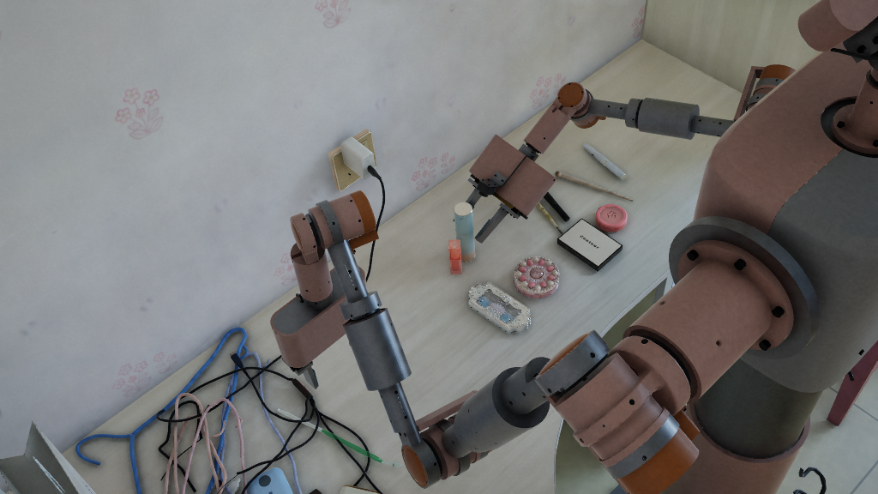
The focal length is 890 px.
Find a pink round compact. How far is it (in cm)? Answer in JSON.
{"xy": [529, 271], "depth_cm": 158.9}
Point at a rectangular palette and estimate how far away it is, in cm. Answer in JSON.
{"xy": [593, 250], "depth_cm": 162.3}
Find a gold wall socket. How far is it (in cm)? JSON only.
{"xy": [335, 157], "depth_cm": 149.0}
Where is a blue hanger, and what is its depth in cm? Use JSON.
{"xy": [133, 462], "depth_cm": 141.0}
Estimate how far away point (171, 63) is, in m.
1.170
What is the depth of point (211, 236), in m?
1.403
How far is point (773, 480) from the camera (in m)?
1.359
